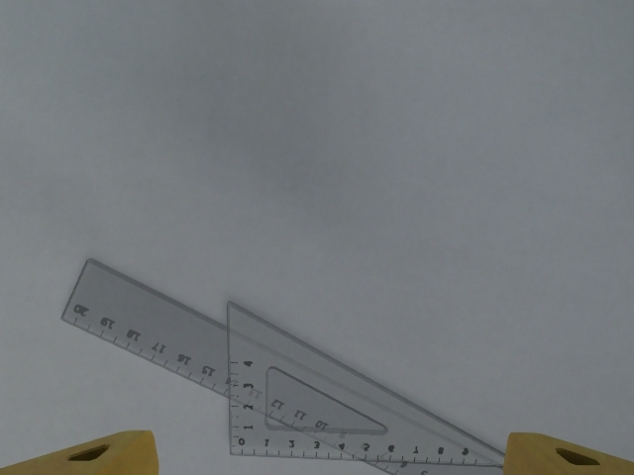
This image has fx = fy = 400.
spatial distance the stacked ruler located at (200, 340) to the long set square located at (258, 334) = 0.9 inches
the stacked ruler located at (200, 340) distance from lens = 5.7 inches
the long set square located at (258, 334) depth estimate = 5.6 inches
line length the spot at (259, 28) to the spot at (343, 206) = 2.3 inches
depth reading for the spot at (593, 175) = 5.0 inches
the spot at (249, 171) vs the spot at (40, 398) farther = The spot at (40, 398)
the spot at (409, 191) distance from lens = 5.1 inches
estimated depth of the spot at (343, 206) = 5.1 inches
